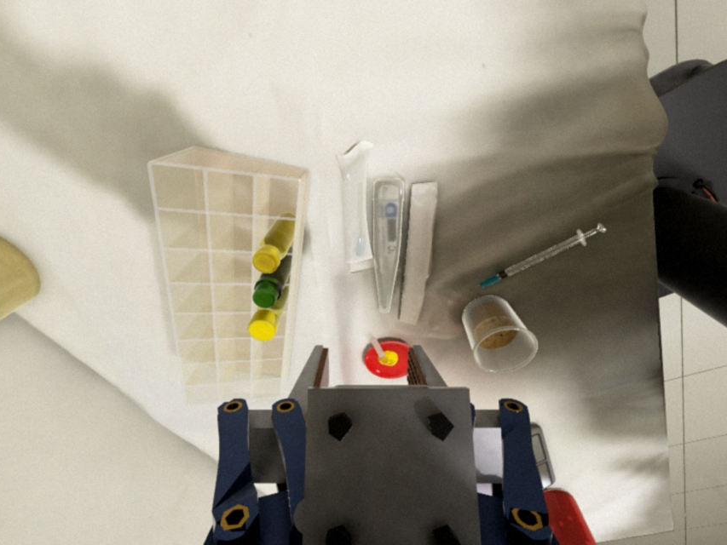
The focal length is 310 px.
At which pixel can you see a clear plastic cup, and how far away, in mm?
(481,311), 301 mm

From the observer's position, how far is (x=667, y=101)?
0.563 metres

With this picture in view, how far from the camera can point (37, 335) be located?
350mm

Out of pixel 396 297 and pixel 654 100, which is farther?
pixel 396 297

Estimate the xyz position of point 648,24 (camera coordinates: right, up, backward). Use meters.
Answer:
(0.733, 0.642, -0.809)

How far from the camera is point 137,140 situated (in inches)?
8.80

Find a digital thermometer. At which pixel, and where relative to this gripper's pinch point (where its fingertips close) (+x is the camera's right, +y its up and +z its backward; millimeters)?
(388, 234), offset (19, 84, -100)

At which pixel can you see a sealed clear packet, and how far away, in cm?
(353, 243), 27.7 cm

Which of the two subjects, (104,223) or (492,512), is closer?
(492,512)

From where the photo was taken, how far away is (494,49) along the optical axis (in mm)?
213

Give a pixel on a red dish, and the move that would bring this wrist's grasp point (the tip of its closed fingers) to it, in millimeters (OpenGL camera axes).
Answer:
(374, 362), offset (10, -57, -197)

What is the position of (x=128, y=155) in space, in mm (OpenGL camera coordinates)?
(-177, 88, -229)

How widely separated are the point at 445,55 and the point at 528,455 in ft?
0.784

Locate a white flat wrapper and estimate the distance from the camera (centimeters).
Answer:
[420, 209], 26.8 centimeters

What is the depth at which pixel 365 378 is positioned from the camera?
38.6 cm

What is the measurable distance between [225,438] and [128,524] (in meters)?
0.429

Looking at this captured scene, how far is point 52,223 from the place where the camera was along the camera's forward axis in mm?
279

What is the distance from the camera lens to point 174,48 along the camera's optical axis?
0.666 feet

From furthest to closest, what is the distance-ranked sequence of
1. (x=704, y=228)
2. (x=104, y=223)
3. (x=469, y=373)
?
(x=704, y=228) > (x=469, y=373) > (x=104, y=223)

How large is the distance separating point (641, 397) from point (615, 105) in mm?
368

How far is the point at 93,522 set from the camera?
1.082 feet

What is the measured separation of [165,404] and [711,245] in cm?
83.4
